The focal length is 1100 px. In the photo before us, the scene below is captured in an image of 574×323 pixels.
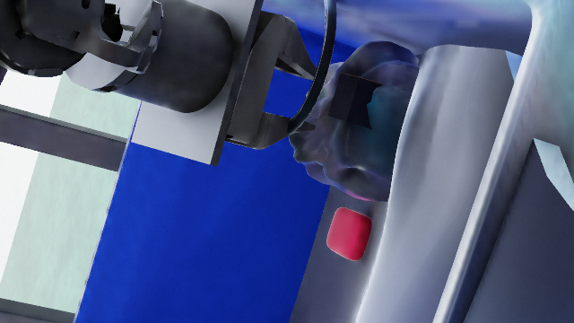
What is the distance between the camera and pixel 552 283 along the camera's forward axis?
0.36m

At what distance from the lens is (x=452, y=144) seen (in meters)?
0.50

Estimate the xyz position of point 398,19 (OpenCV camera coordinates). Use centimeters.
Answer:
(6.1, -7.8, 60.5)

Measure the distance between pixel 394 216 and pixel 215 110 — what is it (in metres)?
0.11

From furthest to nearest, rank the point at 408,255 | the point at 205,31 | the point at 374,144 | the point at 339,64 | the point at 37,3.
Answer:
the point at 339,64 → the point at 374,144 → the point at 205,31 → the point at 408,255 → the point at 37,3

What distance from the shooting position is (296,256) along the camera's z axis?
3.364ft

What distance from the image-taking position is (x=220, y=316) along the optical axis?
3.324 feet

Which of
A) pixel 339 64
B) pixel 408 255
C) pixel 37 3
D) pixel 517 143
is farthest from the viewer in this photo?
pixel 339 64

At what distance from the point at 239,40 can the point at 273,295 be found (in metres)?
0.49

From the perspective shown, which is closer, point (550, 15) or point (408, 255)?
point (550, 15)

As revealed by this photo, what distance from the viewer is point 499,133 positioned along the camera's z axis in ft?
1.38

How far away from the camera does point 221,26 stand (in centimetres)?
57.3

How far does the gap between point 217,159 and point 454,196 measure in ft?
0.48

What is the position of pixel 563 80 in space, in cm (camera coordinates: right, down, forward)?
(10.2, -3.0, 40.6)

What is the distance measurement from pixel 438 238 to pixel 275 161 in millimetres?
533

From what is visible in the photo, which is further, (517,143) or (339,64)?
(339,64)

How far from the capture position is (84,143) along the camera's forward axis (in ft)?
3.45

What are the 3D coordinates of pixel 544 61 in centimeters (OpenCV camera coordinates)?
(9.4, -3.7, 40.4)

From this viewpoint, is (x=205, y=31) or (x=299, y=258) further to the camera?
(x=299, y=258)

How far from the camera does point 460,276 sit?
0.42 metres

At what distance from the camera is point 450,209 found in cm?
47.5

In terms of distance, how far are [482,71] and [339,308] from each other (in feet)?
1.22

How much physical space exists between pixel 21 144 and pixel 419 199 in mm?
585
